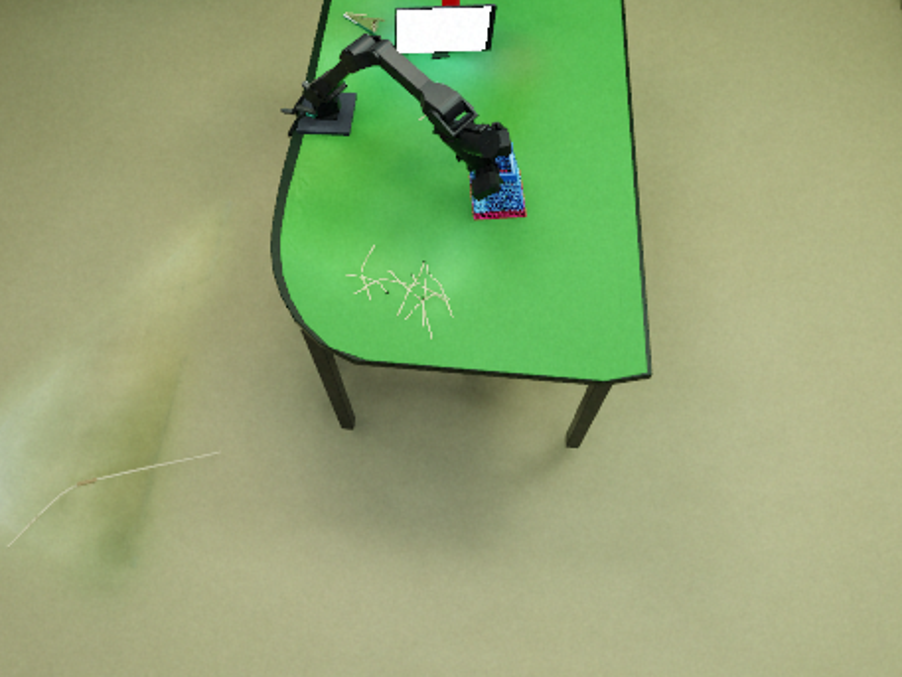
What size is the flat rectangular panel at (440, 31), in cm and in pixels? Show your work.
Actual size ~ 26.7 cm
Endpoints: (395, 33), (493, 30)
Size in pixels = sqrt((493 - 395)**2 + (33 - 30)**2) = 98 px
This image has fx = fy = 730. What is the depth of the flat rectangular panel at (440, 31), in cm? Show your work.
Depth = focal length * actual size / size in pixels = 730 * 26.7 / 98 = 198.9 cm
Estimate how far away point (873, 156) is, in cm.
269.8
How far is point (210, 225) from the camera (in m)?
2.692
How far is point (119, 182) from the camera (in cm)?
281.7
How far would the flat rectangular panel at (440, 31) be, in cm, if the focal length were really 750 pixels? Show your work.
Depth = focal length * actual size / size in pixels = 750 * 26.7 / 98 = 204.3 cm
